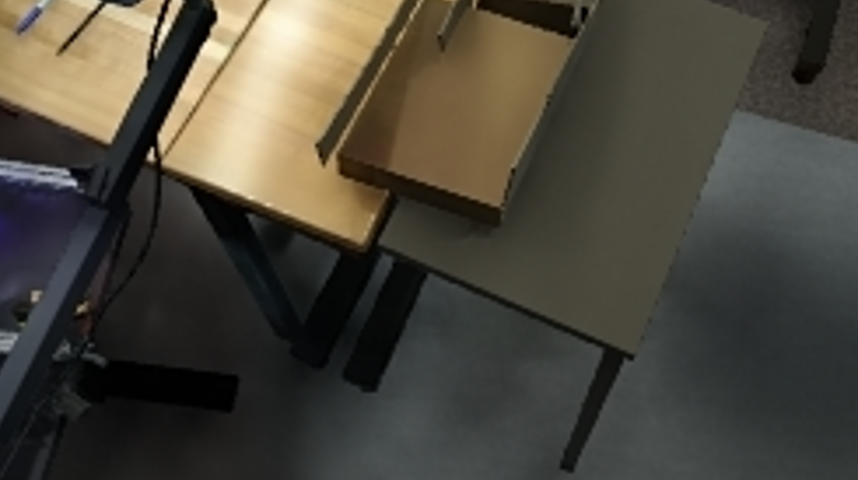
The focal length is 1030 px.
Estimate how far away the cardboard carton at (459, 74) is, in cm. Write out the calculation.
Actual size ≈ 24.8 cm
Opposite edges: (381, 38), (549, 117)
Size in the image = sqrt((549 - 381)^2 + (117 - 38)^2) = 186 px
Depth = focal length * actual size / size in the image = 1030 * 24.8 / 186 = 137.3 cm
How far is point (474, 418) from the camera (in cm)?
219.4
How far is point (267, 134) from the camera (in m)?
1.429
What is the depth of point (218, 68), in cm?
147.7
